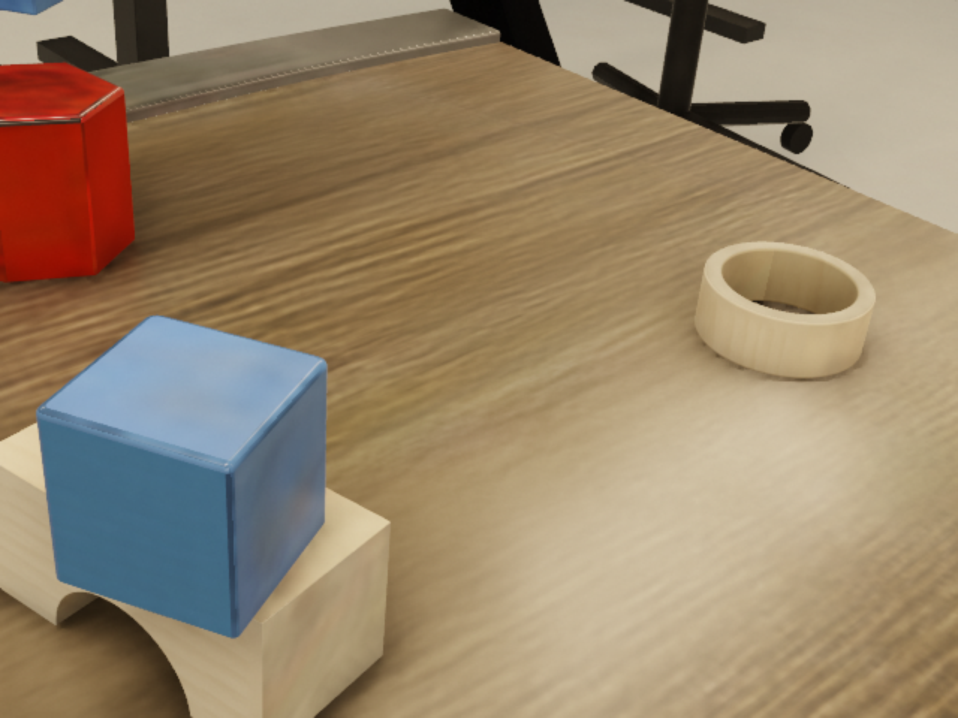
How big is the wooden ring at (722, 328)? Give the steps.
Physical span ≈ 4.0 cm
Edges: (699, 293), (868, 326)
Span in pixels = √((868 − 699)² + (326 − 293)²) = 172 px
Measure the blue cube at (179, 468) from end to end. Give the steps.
Physical span ≈ 4.1 cm
Edges: (143, 608), (216, 329)
Span in pixels = √((216 − 143)² + (608 − 329)²) = 288 px
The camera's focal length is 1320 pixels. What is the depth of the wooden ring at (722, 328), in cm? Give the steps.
Depth = focal length × physical span / span in pixels = 1320 × 4.0 / 172 = 30.7 cm
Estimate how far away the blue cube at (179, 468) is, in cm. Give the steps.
Depth = focal length × physical span / span in pixels = 1320 × 4.1 / 288 = 18.8 cm
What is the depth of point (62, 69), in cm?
32.4
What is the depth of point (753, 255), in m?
0.328
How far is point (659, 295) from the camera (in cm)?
33.7
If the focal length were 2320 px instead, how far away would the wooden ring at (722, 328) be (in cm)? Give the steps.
Depth = focal length × physical span / span in pixels = 2320 × 4.0 / 172 = 54.0 cm
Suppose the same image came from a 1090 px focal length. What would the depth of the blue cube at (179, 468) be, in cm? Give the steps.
Depth = focal length × physical span / span in pixels = 1090 × 4.1 / 288 = 15.5 cm
